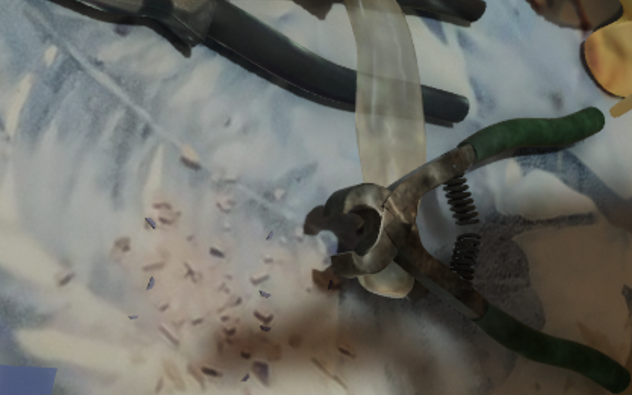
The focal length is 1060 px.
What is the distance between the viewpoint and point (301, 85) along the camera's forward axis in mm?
441

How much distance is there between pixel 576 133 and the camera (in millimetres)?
510

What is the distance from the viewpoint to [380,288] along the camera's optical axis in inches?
16.87

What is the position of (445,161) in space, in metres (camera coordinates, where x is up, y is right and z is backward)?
(0.015, 0.054, -0.445)

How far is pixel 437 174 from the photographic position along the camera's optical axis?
44.0cm

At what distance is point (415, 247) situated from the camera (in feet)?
1.387

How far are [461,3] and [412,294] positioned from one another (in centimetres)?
13.8

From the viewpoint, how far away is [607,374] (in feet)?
1.616

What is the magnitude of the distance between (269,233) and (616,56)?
222mm

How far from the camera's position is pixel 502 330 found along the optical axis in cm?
45.0

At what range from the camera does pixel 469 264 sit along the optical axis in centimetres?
45.0

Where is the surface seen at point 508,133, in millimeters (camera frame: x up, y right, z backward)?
(28, 85, -473)
